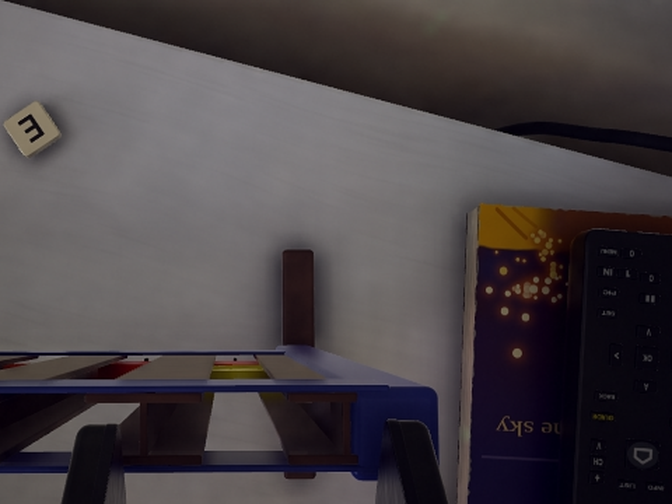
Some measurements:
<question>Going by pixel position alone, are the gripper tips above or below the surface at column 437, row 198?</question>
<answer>Below.</answer>
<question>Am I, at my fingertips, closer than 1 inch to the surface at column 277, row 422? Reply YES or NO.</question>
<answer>NO.</answer>
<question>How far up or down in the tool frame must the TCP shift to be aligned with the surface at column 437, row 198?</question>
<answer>Down by 3.2 inches.</answer>
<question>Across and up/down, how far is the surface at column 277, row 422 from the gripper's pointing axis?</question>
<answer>Right by 0.3 inches, down by 1.3 inches.</answer>
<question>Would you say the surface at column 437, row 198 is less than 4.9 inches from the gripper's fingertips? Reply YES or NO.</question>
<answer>NO.</answer>
